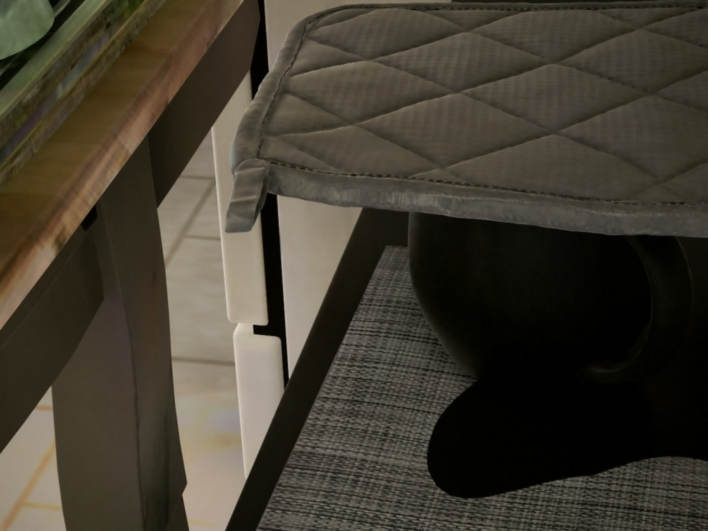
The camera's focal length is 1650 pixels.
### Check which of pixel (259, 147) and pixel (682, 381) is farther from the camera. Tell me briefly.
Pixel (682, 381).

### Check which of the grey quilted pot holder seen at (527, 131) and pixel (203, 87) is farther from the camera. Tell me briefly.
Pixel (203, 87).

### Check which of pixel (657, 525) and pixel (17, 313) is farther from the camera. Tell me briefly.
Pixel (17, 313).

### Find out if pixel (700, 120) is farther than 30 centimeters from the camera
yes

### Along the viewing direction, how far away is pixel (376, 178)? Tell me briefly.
The camera is 55.8 centimeters from pixel (376, 178).

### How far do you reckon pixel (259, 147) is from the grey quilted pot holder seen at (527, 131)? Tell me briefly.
Approximately 9.9 centimeters.

